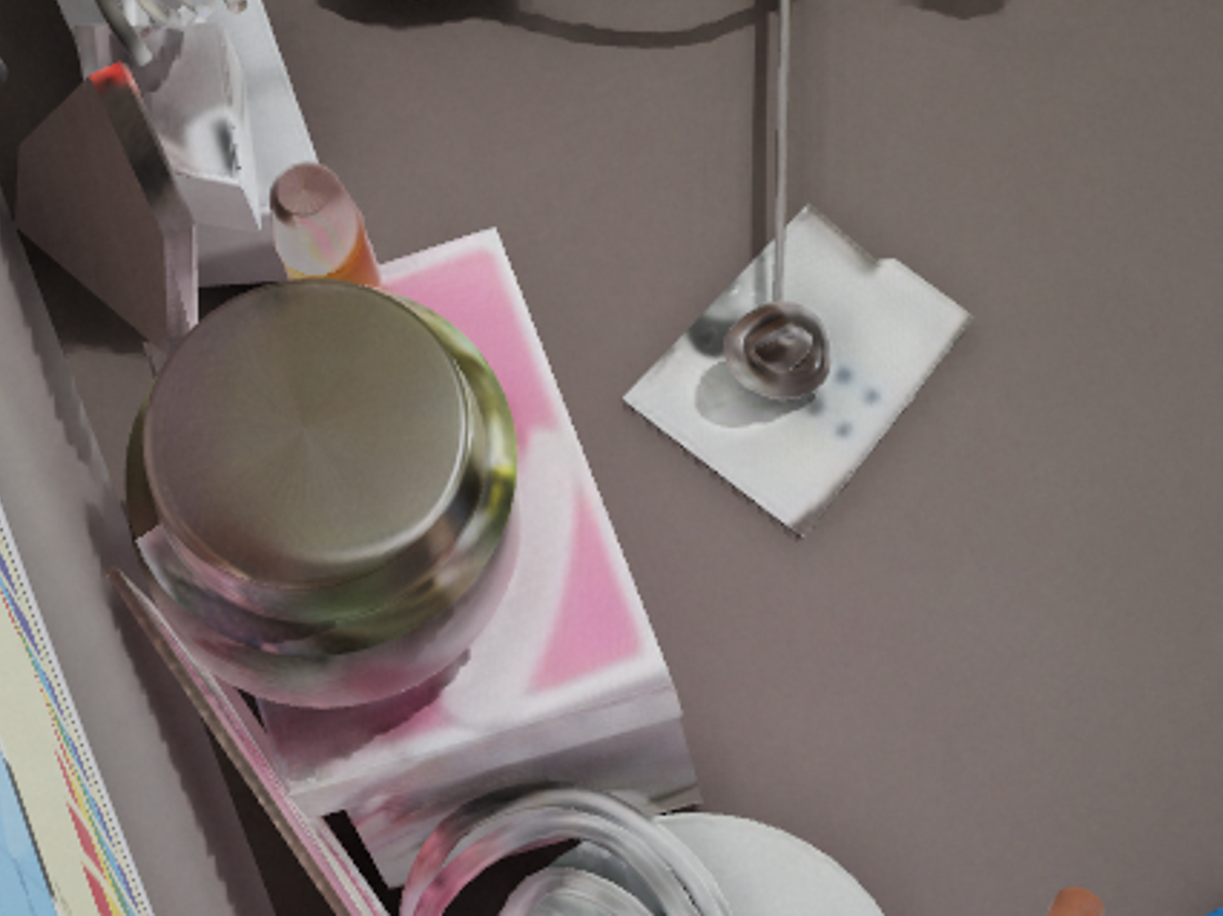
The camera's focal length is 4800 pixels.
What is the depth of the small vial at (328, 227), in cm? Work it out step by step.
Physical size: about 1.6 cm
Edges: (276, 244), (361, 217)
Size in the image = sqrt((361 - 276)^2 + (244 - 217)^2) = 89 px
Distance from the camera = focal length * physical size / size in the image = 4800 * 1.6 / 89 = 86.3 cm
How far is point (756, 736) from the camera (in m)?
0.923
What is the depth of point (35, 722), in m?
0.549
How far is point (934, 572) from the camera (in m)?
0.930
